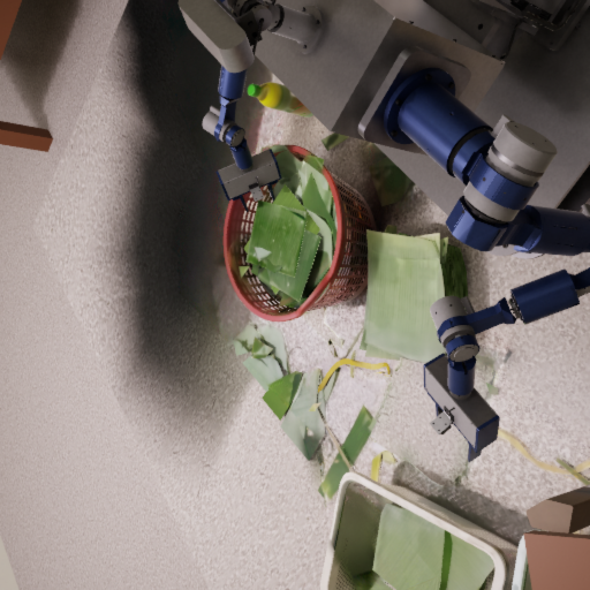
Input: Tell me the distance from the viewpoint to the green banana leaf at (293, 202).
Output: It's roughly 2.17 m from the lens.
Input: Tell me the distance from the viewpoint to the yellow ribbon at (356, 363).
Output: It's roughly 2.20 m from the lens.
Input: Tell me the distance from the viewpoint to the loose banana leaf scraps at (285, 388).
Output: It's roughly 2.37 m from the lens.
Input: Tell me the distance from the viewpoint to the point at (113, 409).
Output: It's roughly 3.10 m from the lens.
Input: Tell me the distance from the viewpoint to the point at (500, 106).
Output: It's roughly 1.48 m from the lens.
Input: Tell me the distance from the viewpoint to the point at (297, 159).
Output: It's roughly 2.09 m from the lens.
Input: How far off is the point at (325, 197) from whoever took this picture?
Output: Roughly 2.04 m from the viewpoint.
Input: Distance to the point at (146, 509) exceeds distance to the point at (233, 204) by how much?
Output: Depth difference is 0.65 m.
